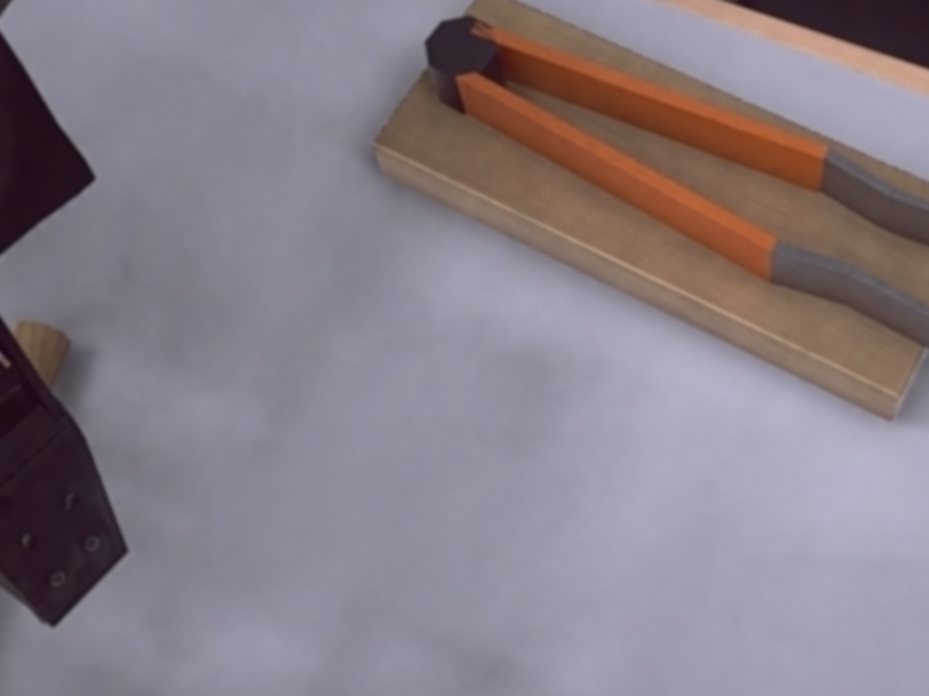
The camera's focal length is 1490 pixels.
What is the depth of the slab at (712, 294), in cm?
50.7
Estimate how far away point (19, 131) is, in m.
0.311
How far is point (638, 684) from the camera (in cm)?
45.4
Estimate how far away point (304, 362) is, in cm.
50.6
